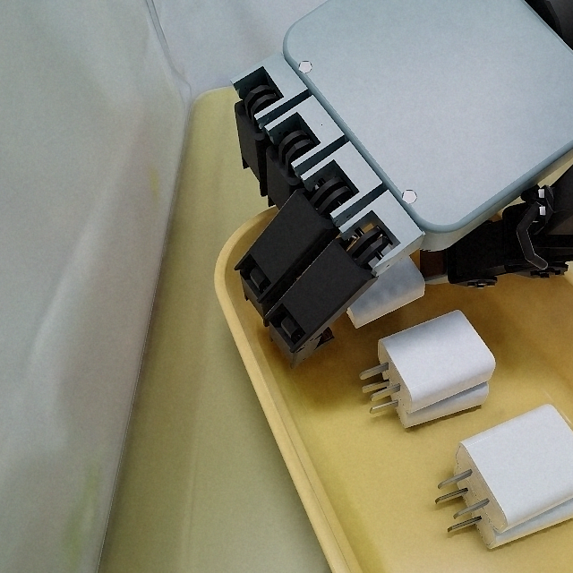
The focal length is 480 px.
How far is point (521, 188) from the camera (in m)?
0.183
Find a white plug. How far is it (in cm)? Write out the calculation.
Location: (416, 374)
Endpoints: (409, 327), (440, 400)
Size in pixels = √((440 − 409)² + (400 − 327)²) = 79 px
True size ≈ 3.8 cm
Distance = focal length × true size / size in pixels = 480 × 3.8 / 79 = 23.1 cm
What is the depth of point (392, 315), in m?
0.303
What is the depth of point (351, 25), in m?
0.190
